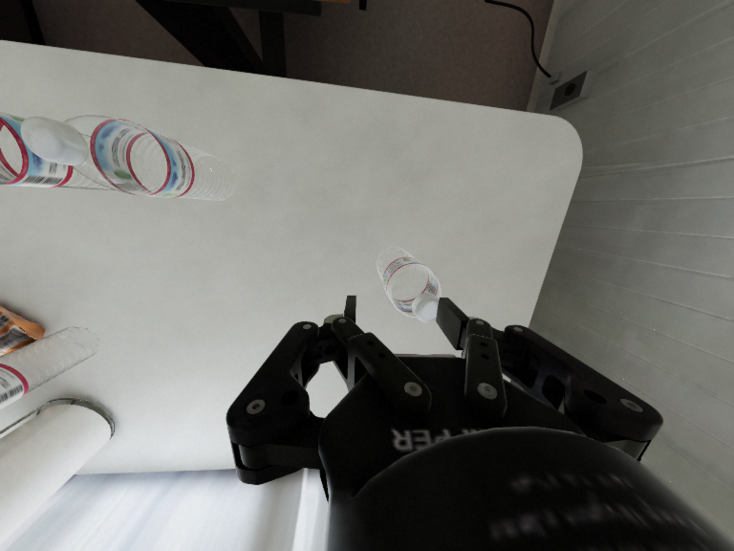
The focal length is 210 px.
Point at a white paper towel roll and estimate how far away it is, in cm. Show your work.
Pixel: (39, 473)
Endpoints: (6, 434), (58, 488)
Size in pixels = √((58 - 6)² + (488 - 434)²) = 75 px
True size ≈ 12.6 cm
Distance from the camera = focal length · true size / size in pixels = 210 · 12.6 / 75 = 35.3 cm
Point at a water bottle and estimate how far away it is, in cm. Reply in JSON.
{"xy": [191, 175], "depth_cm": 23.5}
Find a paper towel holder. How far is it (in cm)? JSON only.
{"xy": [103, 411], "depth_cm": 43.1}
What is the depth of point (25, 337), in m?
0.35
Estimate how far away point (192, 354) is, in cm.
41.8
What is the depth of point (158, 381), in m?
0.43
